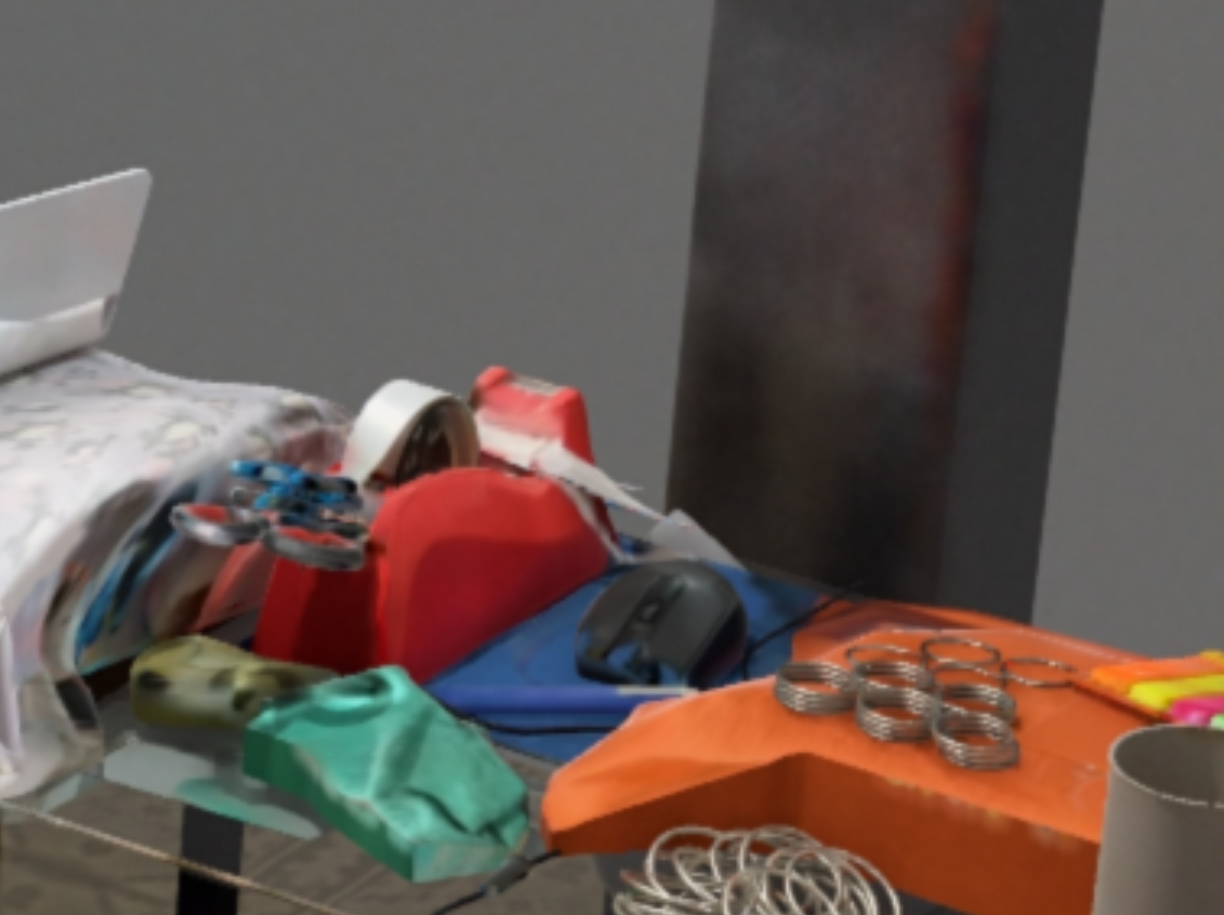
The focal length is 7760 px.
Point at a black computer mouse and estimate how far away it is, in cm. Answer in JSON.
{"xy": [654, 624], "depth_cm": 340.1}
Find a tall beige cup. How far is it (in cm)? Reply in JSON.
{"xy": [1167, 812], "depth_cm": 303.8}
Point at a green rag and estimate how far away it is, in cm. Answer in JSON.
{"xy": [449, 806], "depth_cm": 323.4}
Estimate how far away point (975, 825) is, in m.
3.213
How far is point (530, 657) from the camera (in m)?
3.423
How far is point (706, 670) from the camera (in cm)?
340.3
